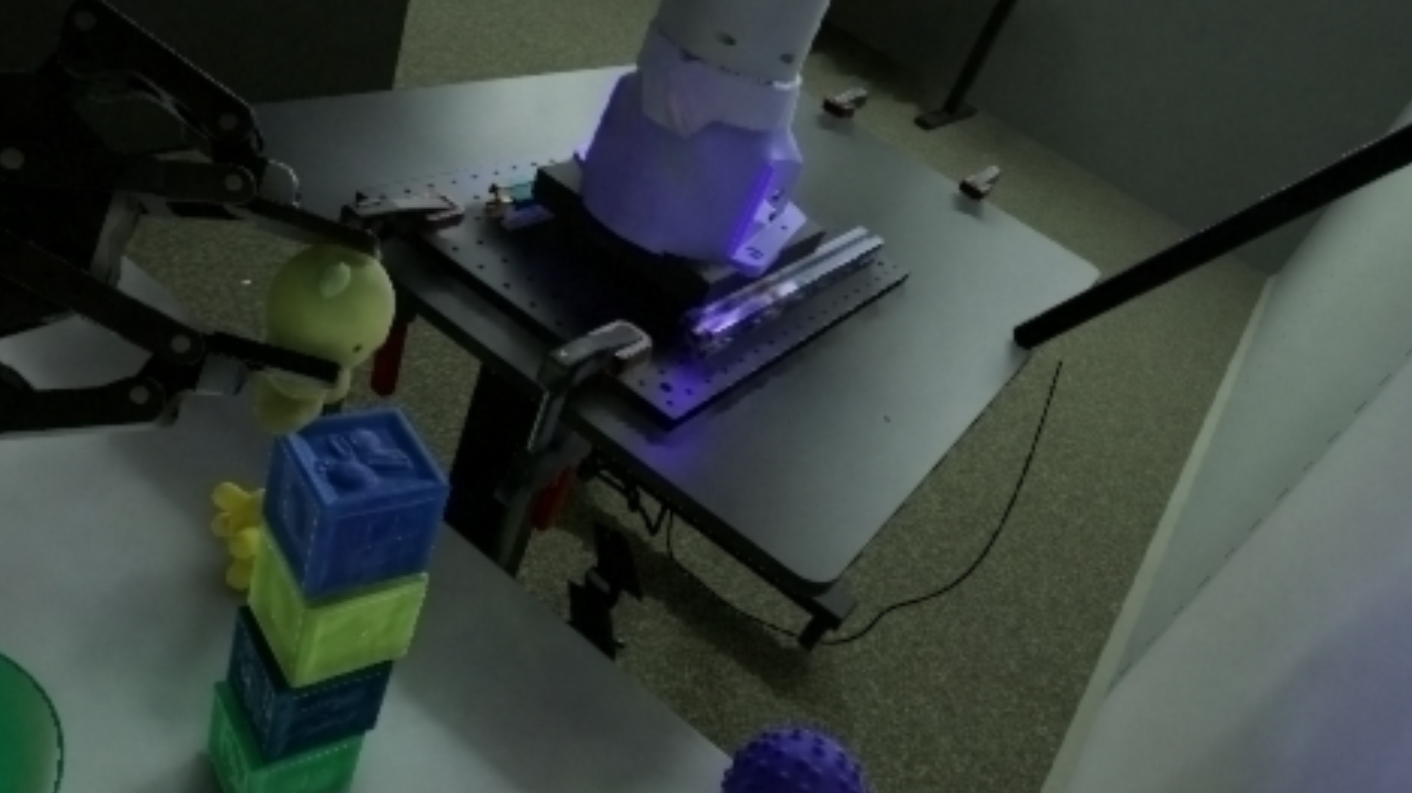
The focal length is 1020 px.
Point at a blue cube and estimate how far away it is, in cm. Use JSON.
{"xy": [324, 529], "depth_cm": 39.5}
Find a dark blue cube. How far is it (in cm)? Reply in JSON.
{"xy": [348, 704], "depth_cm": 48.2}
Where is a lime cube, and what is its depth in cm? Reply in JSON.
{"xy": [318, 649], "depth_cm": 44.1}
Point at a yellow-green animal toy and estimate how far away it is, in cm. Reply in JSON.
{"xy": [348, 315], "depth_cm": 32.5}
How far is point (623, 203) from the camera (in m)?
0.76
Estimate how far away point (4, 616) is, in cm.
53.5
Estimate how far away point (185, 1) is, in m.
1.90
